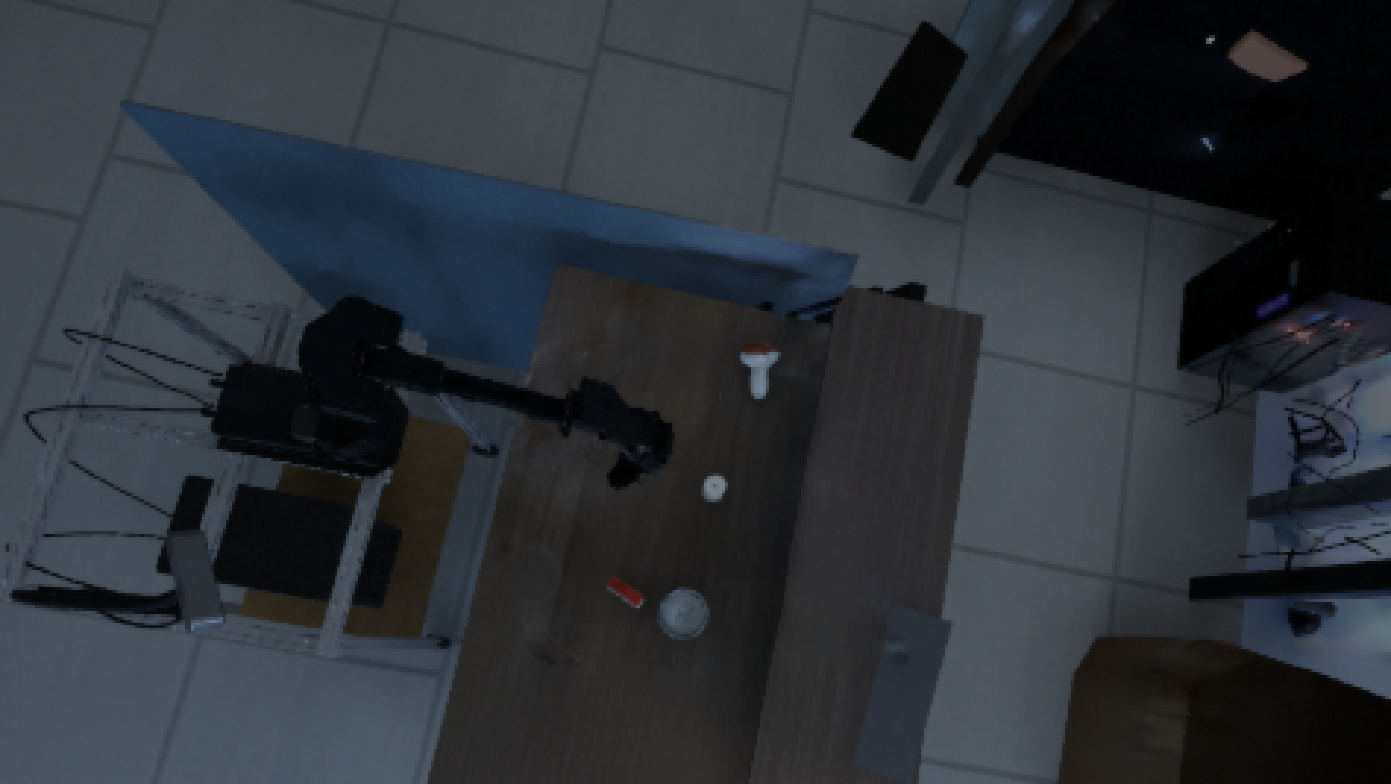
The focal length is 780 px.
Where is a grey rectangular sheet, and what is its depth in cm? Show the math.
Position in the image: (902, 726)
Edges: (881, 774), (925, 613)
Size in the image = √((925 − 881)² + (774 − 613)²) = 167 px
Real size ≈ 19.9 cm
Depth = focal length × real size / size in the image = 780 × 19.9 / 167 = 92.9 cm
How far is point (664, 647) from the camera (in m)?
1.05
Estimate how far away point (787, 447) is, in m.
1.11
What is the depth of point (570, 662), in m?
1.03
